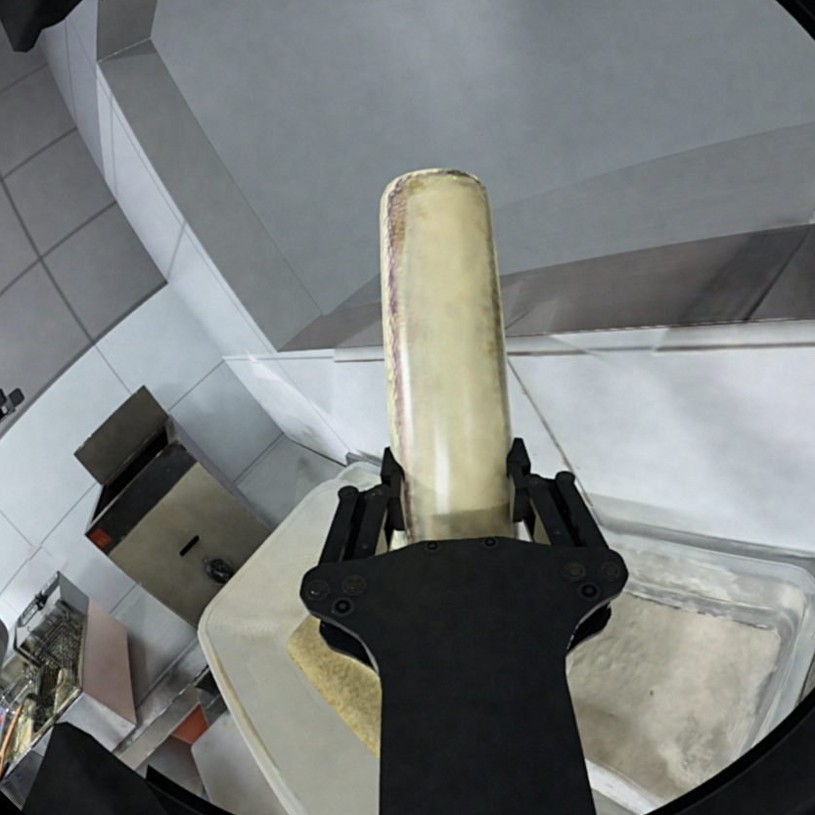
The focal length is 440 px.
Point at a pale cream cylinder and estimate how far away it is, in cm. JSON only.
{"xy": [436, 445], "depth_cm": 15.1}
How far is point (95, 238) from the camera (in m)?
0.960
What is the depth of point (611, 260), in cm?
34.0
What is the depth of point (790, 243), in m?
0.221
